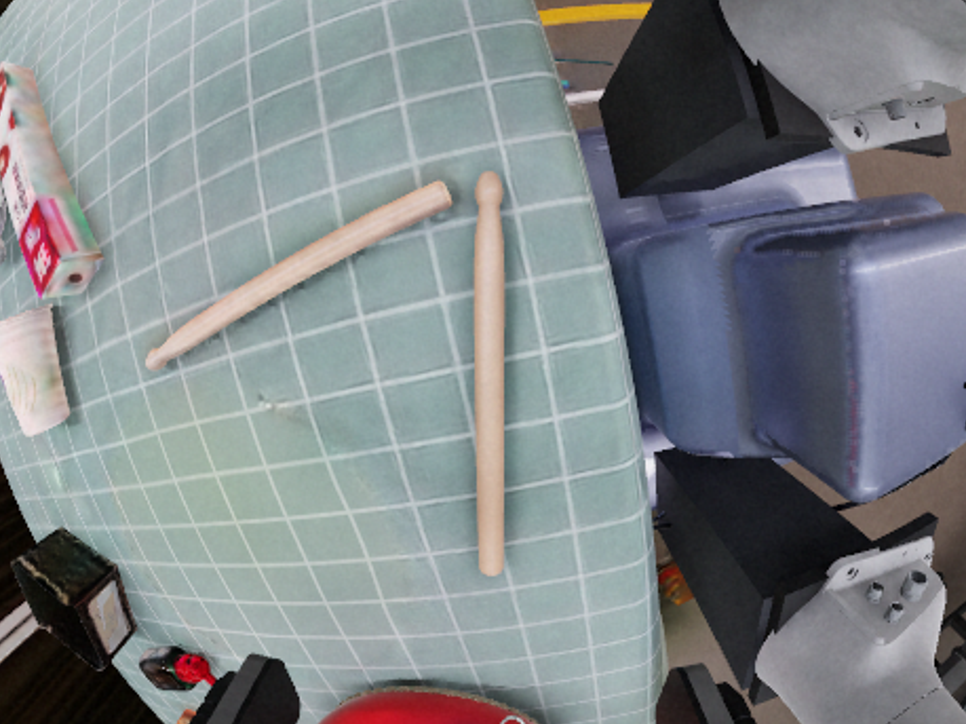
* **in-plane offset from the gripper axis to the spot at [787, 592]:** Right by 23.6 cm; down by 13.8 cm
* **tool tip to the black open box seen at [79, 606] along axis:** 11.2 cm
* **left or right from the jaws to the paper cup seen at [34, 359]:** Left
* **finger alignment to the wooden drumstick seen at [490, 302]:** Right by 0.1 cm; up by 7.6 cm
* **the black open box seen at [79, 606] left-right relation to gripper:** Left
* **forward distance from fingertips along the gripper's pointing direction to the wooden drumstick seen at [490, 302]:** 15.4 cm
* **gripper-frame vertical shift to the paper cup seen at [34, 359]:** Up by 5.6 cm
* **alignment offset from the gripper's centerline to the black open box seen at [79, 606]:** Left by 38.9 cm; down by 17.3 cm
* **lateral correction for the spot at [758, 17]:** Right
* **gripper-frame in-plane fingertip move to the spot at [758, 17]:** Right by 15.4 cm; up by 25.3 cm
